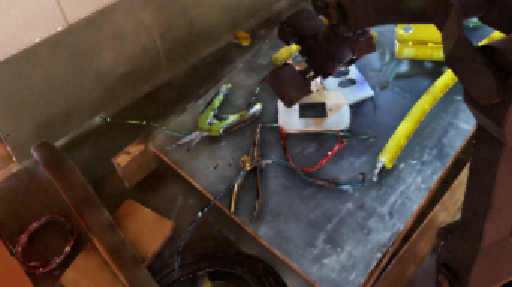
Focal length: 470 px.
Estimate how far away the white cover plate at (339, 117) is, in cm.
80.9
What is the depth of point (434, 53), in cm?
88.2
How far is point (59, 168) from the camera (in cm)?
75.0
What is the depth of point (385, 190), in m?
0.706
